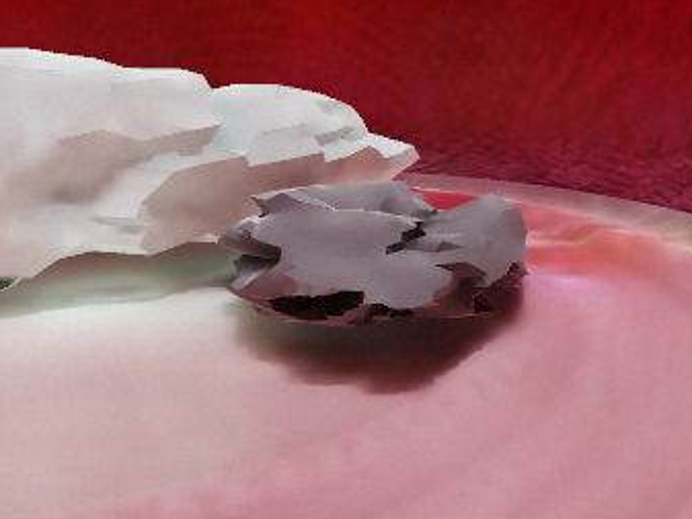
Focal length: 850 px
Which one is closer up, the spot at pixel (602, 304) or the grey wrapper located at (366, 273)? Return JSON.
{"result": "grey wrapper located at (366, 273)"}
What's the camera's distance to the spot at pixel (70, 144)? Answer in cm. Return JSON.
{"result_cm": 12.2}
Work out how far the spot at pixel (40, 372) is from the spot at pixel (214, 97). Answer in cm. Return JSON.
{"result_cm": 5.9}
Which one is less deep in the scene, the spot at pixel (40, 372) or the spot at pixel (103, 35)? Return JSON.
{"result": "spot at pixel (40, 372)"}
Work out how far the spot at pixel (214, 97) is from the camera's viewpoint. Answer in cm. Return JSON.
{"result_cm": 14.1}
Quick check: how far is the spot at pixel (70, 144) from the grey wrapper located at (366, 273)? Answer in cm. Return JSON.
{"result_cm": 5.3}
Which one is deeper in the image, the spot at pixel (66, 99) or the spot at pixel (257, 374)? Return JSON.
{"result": "spot at pixel (66, 99)"}
